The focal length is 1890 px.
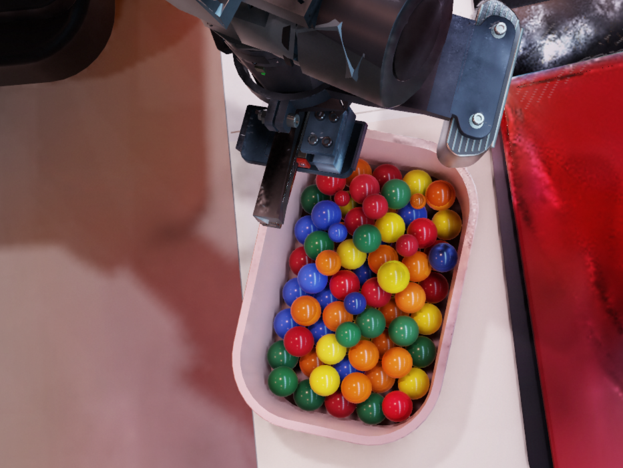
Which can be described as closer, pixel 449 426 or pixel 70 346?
pixel 449 426

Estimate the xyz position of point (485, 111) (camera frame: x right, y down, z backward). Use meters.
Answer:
(0.081, -0.057, -0.878)

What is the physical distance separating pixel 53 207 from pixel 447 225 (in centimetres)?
93.2

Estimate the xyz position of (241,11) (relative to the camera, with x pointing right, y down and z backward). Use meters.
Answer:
(-0.030, -0.095, -0.806)

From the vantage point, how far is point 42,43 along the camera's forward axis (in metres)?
1.811

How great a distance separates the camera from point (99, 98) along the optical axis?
1941 mm

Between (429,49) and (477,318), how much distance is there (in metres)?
0.302

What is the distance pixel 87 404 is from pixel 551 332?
36.32 inches

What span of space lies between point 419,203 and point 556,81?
106mm

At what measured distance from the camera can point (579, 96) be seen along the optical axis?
1.072 metres

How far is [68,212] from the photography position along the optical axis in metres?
1.930

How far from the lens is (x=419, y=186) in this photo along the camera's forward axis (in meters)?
1.074

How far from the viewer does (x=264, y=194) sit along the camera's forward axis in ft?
2.939

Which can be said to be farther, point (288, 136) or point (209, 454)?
point (209, 454)

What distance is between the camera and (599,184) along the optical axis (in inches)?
41.86

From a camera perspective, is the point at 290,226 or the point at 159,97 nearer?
the point at 290,226

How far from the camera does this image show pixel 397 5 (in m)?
0.769
